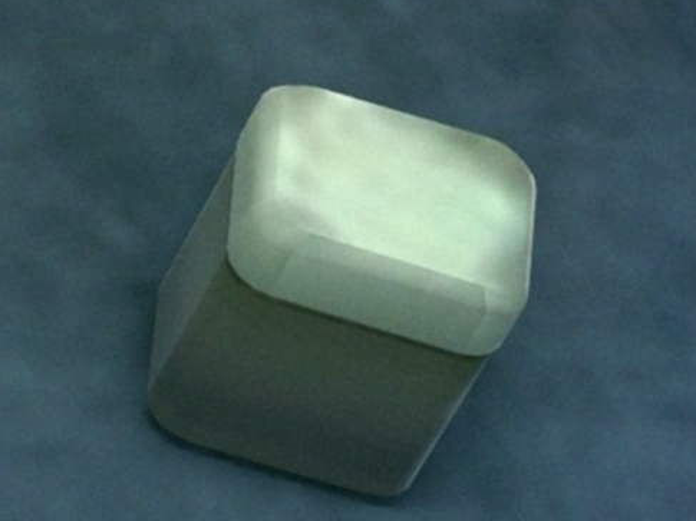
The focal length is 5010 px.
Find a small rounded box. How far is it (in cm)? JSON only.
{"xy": [310, 247], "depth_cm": 50.3}
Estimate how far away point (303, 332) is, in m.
0.511
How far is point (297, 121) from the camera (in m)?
0.515
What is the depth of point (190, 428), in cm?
52.0
